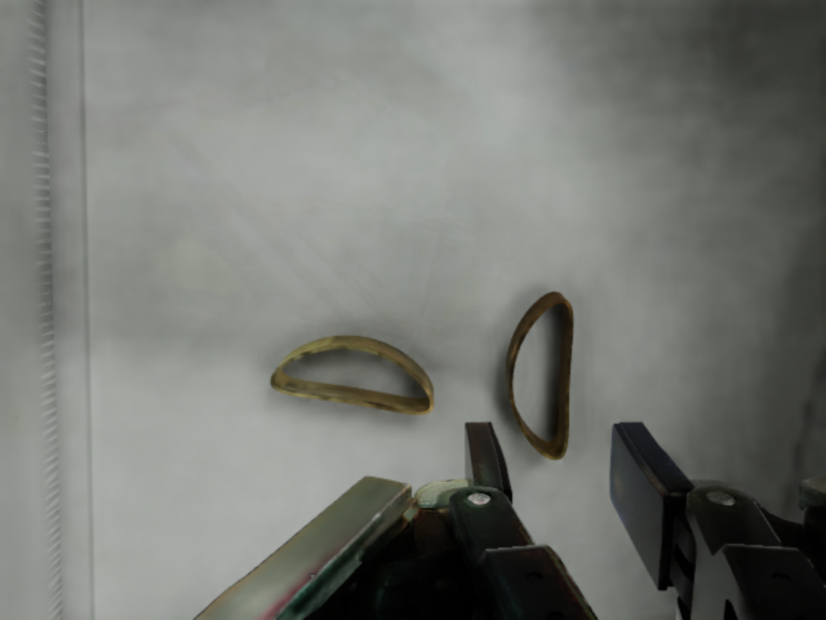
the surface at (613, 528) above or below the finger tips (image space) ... below
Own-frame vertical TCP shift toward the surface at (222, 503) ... down
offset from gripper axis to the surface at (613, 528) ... 1.3 inches right, 2.0 inches down
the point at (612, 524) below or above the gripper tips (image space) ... below
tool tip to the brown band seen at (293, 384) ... 3.5 inches
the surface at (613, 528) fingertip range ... 3.2 inches
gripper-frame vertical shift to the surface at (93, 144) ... 3.1 inches up
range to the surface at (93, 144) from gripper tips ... 6.5 inches
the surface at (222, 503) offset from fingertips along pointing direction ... 2.2 inches
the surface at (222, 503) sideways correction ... 4.0 inches left
